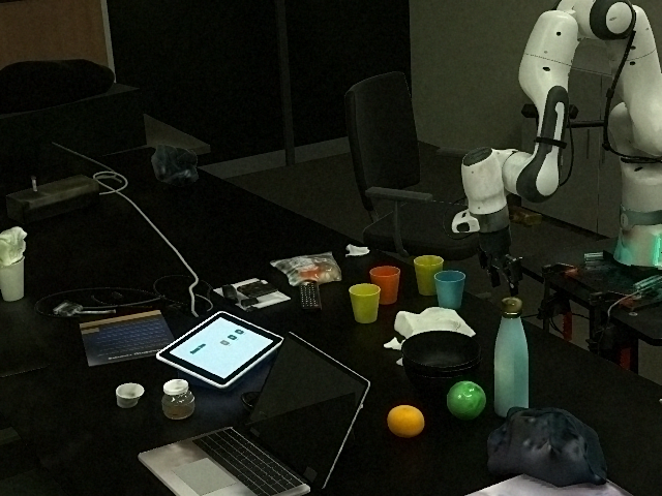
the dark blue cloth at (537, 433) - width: 0.2 m
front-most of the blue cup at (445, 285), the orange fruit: the orange fruit
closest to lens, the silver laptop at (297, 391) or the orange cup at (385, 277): the silver laptop
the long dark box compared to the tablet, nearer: the tablet
